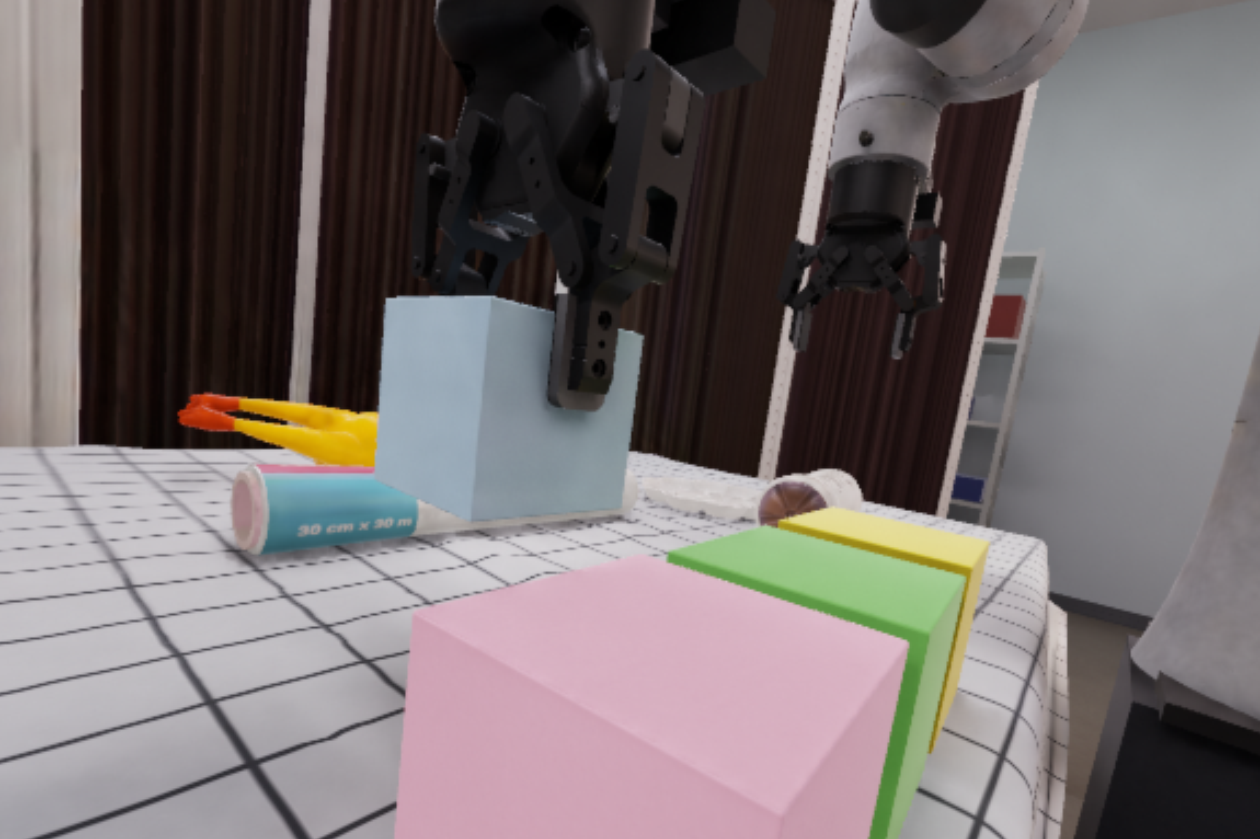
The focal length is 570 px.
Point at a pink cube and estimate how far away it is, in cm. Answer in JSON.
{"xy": [627, 763], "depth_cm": 7.5}
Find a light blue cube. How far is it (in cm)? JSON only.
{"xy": [531, 456], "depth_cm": 19.6}
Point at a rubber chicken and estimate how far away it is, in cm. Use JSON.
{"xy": [351, 430], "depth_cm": 49.6}
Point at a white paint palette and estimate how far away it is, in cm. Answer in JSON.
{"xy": [686, 493], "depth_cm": 67.7}
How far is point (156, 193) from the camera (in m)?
0.670
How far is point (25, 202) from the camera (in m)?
0.546
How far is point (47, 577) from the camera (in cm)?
24.6
